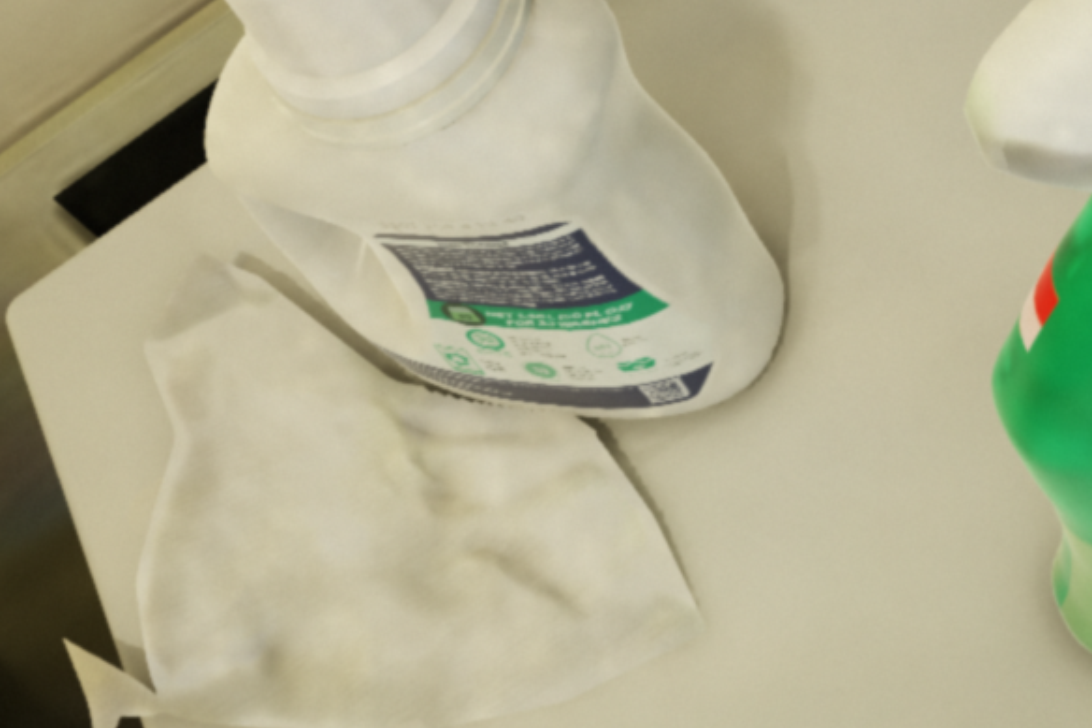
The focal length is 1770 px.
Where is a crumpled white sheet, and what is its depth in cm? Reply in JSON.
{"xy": [277, 609], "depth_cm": 56.3}
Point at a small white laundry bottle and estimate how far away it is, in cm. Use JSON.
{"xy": [576, 276], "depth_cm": 48.3}
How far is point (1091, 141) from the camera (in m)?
0.277
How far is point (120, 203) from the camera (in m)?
0.836
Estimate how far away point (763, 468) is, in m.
0.531
